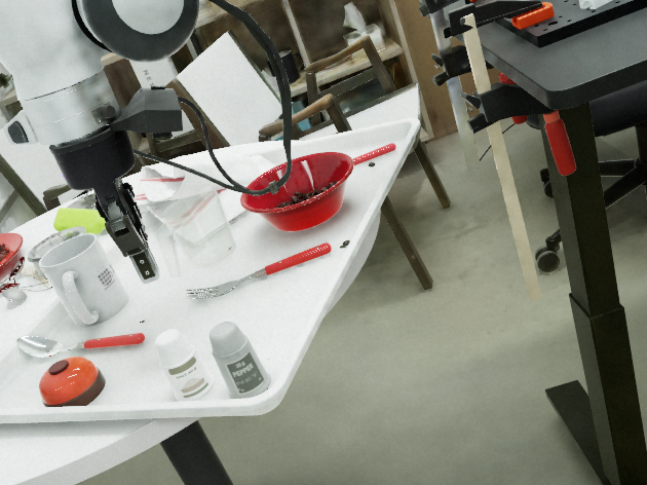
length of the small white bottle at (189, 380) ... 7.6 cm.
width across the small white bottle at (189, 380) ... 3.8 cm.
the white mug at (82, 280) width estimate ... 8.0 cm.
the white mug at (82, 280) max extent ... 12.6 cm.
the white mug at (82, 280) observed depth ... 95.3 cm.
